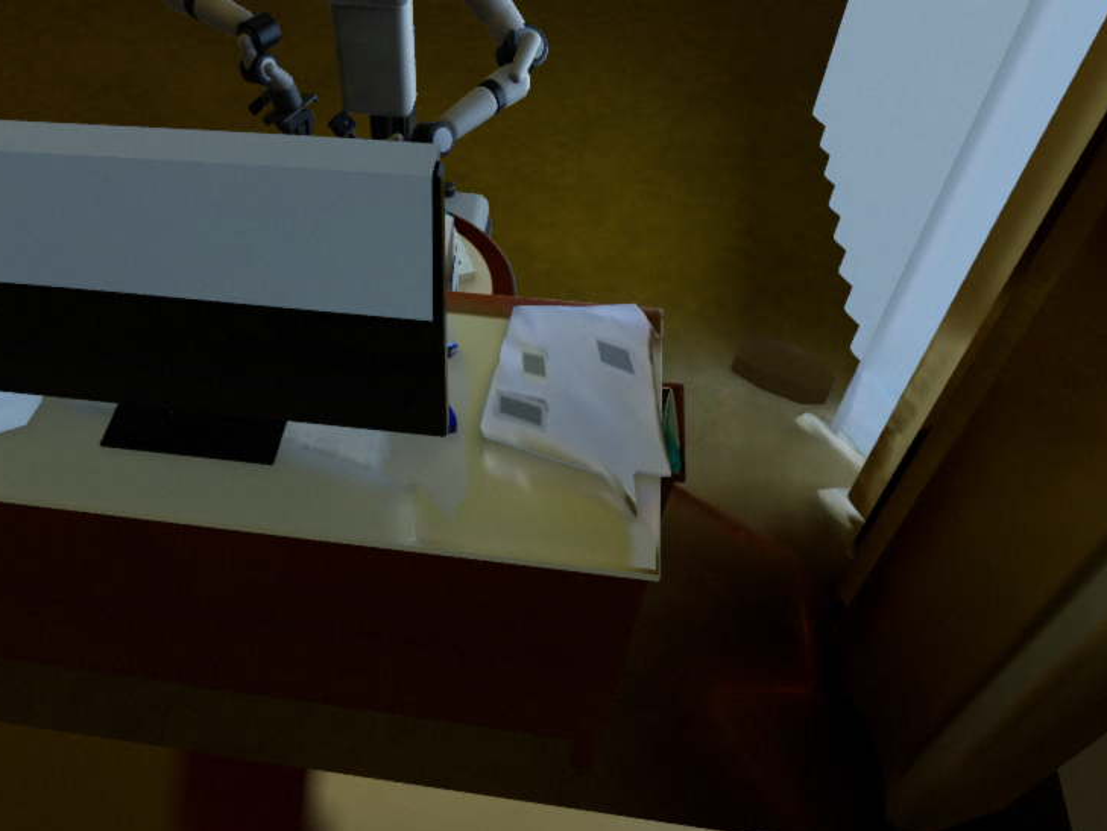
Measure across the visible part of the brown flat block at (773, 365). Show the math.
True span ~ 24.8 cm
Endpoints: (736, 351), (831, 387)
Apparent span = sqrt((831 - 736)**2 + (387 - 351)**2) = 102 px
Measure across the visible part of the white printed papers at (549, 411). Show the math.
True span ~ 26.1 cm
Endpoints: (484, 413), (658, 410)
Apparent span = sqrt((658 - 484)**2 + (413 - 410)**2) = 174 px
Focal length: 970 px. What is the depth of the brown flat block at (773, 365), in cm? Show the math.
Distance from the camera = focal length * true span / apparent span = 970 * 24.8 / 102 = 235.8 cm
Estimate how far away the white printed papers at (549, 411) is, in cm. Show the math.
Distance from the camera = focal length * true span / apparent span = 970 * 26.1 / 174 = 145.5 cm
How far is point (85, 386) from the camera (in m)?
1.42
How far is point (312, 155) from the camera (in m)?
1.04
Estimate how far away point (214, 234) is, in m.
1.12
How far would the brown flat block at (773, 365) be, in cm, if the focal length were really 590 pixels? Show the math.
Distance from the camera = focal length * true span / apparent span = 590 * 24.8 / 102 = 143.5 cm
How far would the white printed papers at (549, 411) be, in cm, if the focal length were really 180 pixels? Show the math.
Distance from the camera = focal length * true span / apparent span = 180 * 26.1 / 174 = 27.0 cm
